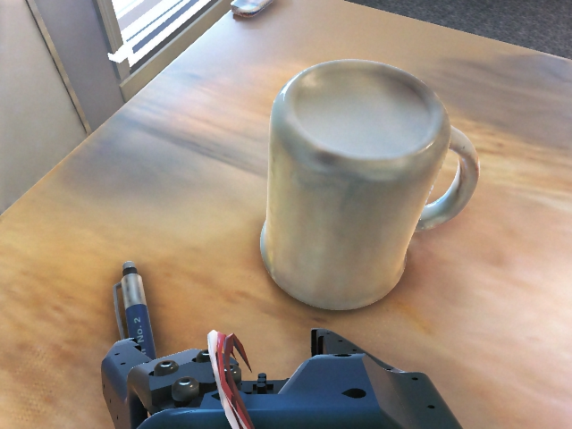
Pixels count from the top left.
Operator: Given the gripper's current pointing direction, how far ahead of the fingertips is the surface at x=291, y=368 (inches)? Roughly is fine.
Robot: 1 inch
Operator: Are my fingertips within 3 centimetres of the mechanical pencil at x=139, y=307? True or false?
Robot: False
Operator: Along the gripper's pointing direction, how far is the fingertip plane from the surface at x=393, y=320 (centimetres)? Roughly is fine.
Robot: 4 centimetres
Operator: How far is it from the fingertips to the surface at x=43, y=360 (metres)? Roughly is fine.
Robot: 0.11 metres
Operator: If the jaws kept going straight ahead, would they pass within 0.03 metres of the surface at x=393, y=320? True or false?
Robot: False
